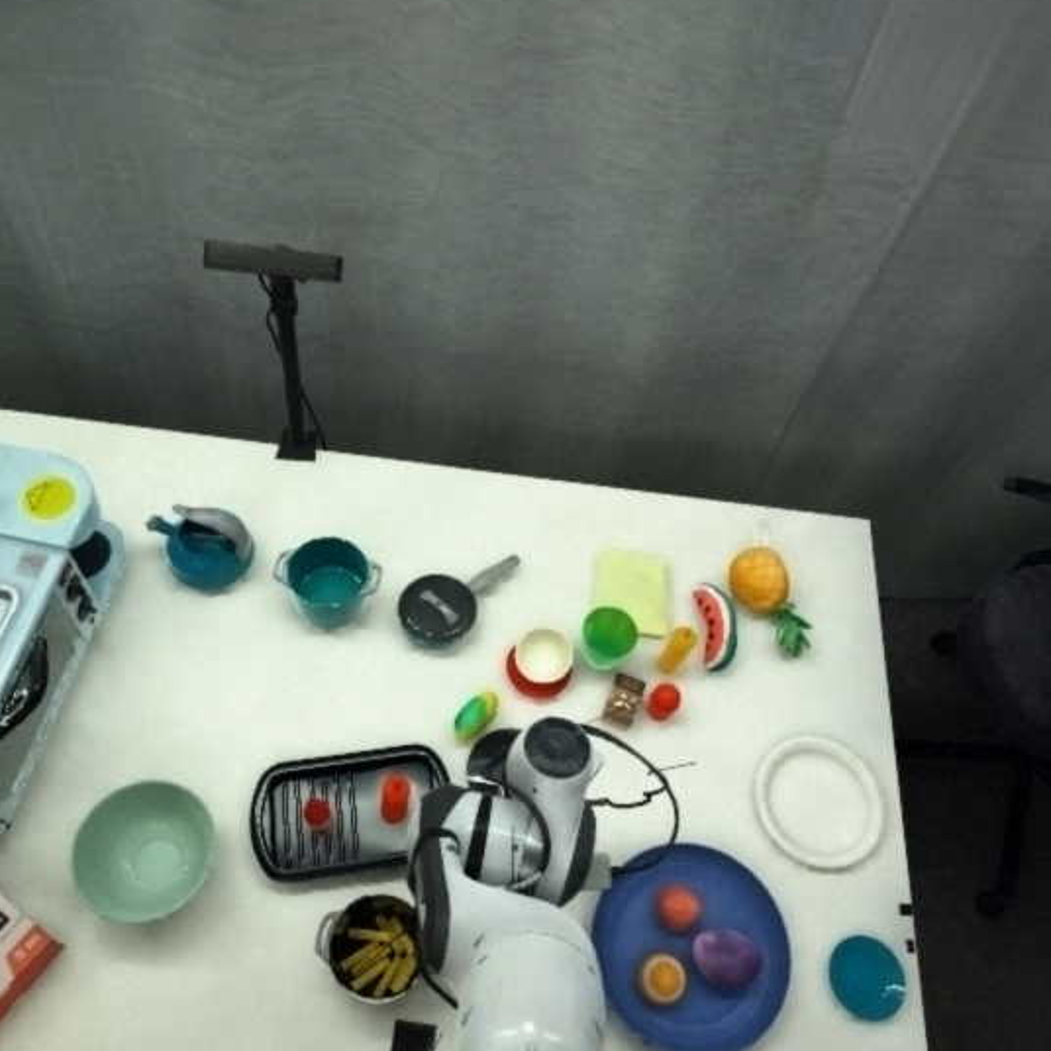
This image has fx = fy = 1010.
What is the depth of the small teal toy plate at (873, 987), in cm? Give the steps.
True size ~ 9.8 cm
Edge pixels: (829, 978), (905, 978)
Apparent size = 905 - 829 = 76 px
Distance = focal length * true size / apparent size = 1010 * 9.8 / 76 = 130.2 cm
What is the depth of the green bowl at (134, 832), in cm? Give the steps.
True size ~ 16.4 cm
Edge pixels: (70, 851), (215, 851)
Apparent size = 215 - 70 = 145 px
Distance = focal length * true size / apparent size = 1010 * 16.4 / 145 = 114.2 cm
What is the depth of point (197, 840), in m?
1.263
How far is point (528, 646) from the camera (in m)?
1.453
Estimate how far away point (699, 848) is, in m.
1.310
